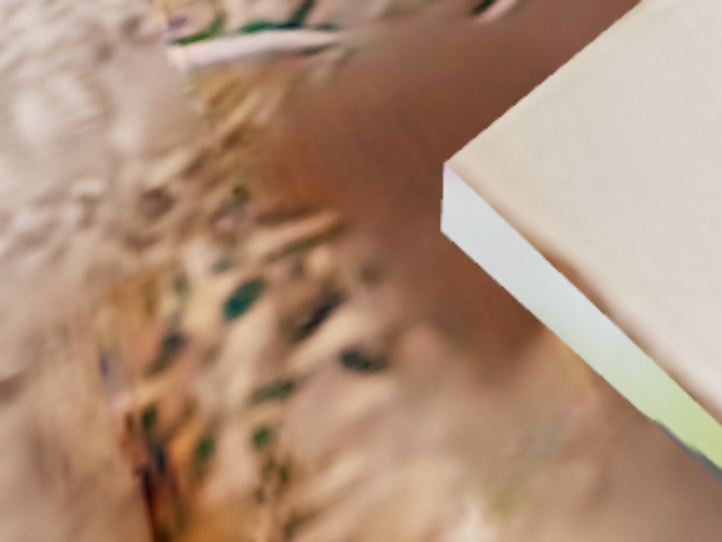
viewer distance to the surface at x=695, y=188	10.9 inches
estimated depth of the surface at x=673, y=425	10.6 inches
the surface at x=699, y=41 to the surface at x=528, y=271 straight line	2.5 inches
camera depth of the surface at x=690, y=402	10.1 inches
